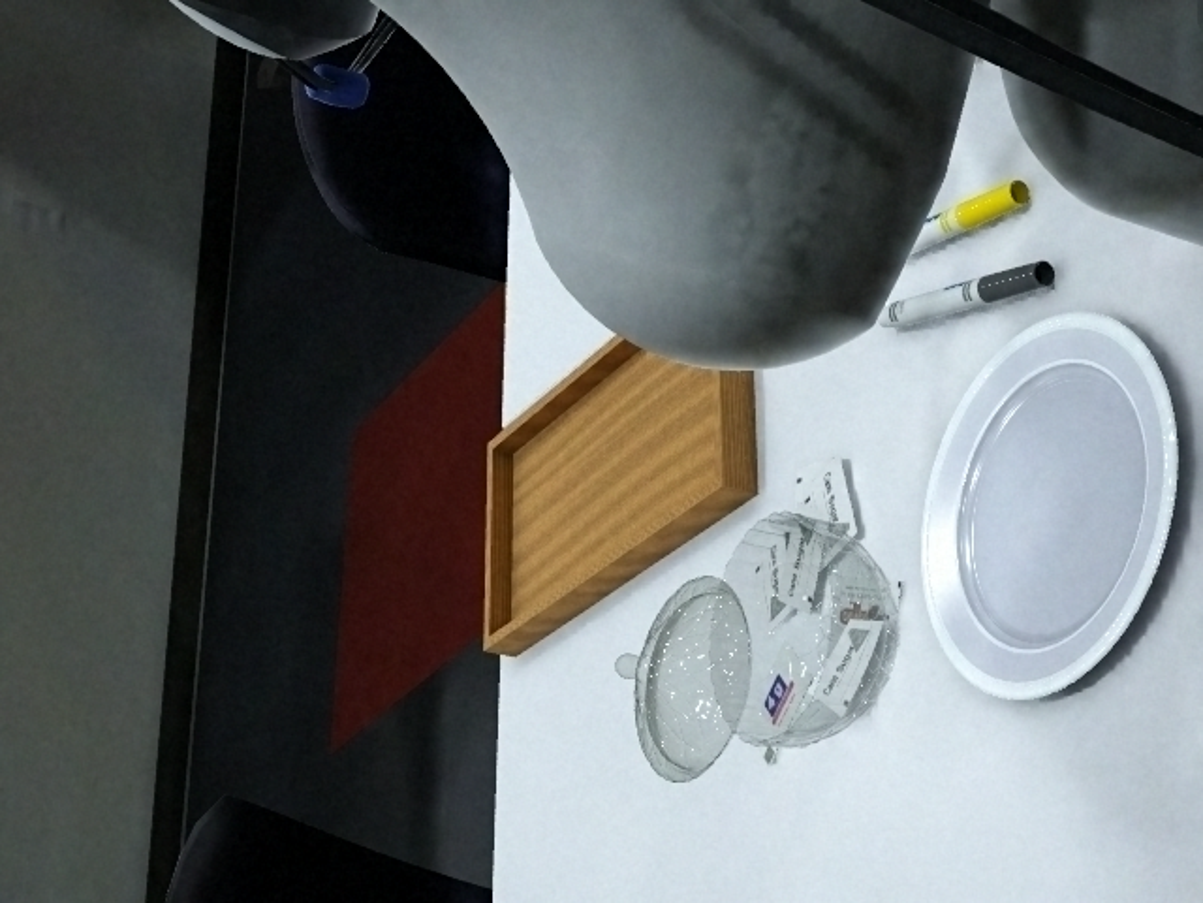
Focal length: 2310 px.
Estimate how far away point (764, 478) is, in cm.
136.4
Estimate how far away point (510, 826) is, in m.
1.560
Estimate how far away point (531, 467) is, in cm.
163.4
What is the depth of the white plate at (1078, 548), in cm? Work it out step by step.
Physical size ≈ 18.8 cm
Edges: (1001, 697), (1096, 314)
Size in the image = √((1096 - 1001)² + (697 - 314)²) = 395 px
Depth = focal length × physical size / size in the image = 2310 × 18.8 / 395 = 109.9 cm
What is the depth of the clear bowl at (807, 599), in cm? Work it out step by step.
Physical size ≈ 11.8 cm
Edges: (797, 746), (811, 517)
Size in the image = √((811 - 797)² + (746 - 517)²) = 229 px
Depth = focal length × physical size / size in the image = 2310 × 11.8 / 229 = 119.0 cm
